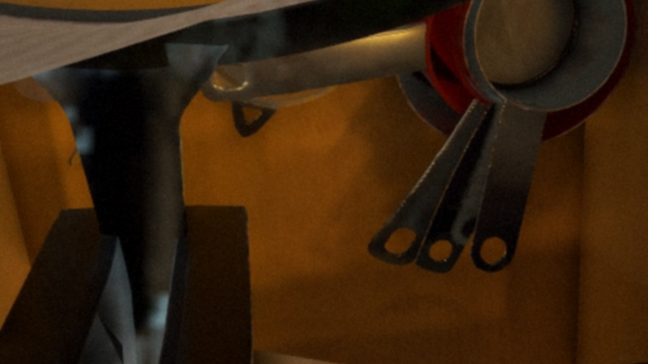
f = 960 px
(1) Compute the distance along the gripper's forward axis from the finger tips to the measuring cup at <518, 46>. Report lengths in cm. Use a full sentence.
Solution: Ignoring sideways offset, the measuring cup at <518, 46> is ahead of the fingertips along the tool axis by 25cm.
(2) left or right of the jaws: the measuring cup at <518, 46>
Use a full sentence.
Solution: In the photo, the measuring cup at <518, 46> is found to the right of the gripper.
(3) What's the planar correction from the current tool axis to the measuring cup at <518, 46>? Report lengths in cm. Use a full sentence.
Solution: In the tool frame, pointing the fingers straight at the measuring cup at <518, 46> calls for a shift of 11cm right and 3cm down.
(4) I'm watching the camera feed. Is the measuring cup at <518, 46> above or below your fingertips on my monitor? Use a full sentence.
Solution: In the photo, the measuring cup at <518, 46> is above the fingertips.
